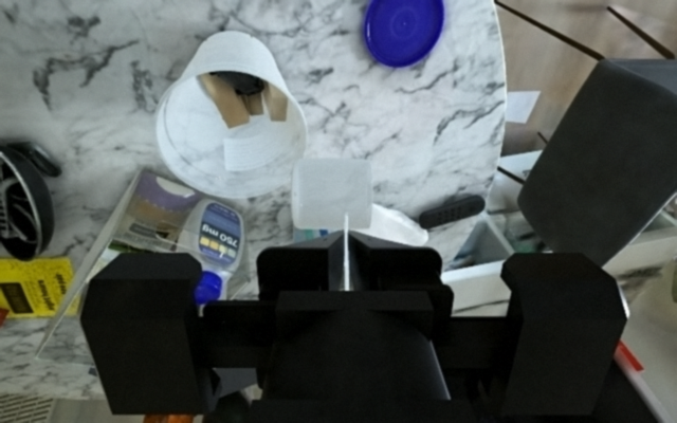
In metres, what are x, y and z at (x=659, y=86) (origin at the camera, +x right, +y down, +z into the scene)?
(0.606, -0.237, 0.673)

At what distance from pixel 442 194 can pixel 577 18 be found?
1075mm

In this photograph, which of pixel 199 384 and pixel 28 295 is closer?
pixel 199 384

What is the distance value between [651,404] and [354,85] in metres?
1.250

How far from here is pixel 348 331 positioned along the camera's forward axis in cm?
9.9

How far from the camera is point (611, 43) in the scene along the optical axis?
1274mm

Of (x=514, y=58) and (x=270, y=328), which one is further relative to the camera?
(x=514, y=58)

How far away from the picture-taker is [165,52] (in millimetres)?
352

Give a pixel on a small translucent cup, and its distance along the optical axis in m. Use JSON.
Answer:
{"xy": [343, 180], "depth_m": 0.206}

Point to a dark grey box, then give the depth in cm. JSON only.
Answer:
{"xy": [607, 140], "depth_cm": 73.5}

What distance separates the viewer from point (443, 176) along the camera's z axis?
0.536 meters

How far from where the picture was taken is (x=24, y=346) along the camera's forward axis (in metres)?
0.610

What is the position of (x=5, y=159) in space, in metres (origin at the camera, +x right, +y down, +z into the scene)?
(-0.332, -0.052, 0.356)

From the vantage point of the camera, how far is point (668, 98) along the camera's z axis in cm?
65.1

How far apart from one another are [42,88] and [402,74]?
37.4cm

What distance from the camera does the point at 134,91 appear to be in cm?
37.1

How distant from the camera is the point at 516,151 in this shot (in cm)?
153.5

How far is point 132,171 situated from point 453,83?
15.91 inches

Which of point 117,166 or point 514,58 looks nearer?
point 117,166
